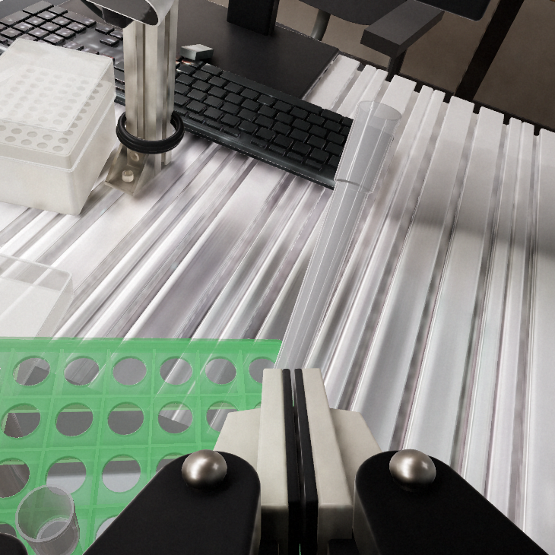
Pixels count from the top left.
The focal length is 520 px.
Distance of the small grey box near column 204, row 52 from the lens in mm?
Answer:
579 mm
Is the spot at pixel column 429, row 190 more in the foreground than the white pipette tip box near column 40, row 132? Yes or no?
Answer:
no
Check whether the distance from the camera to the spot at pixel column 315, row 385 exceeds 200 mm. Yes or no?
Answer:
no
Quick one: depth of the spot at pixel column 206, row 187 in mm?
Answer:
472 mm
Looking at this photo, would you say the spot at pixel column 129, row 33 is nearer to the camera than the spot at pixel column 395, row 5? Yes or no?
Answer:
yes
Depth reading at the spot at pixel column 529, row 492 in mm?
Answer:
334 mm
